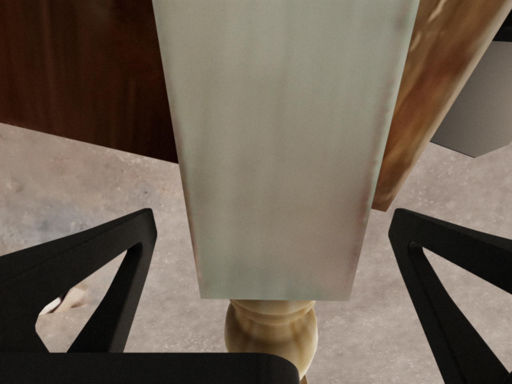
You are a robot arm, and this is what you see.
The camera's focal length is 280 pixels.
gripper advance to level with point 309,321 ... 1.1 cm
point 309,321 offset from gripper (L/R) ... right 2.5 cm
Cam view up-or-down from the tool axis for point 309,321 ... down
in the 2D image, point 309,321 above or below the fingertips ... below
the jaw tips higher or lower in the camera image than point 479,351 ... higher
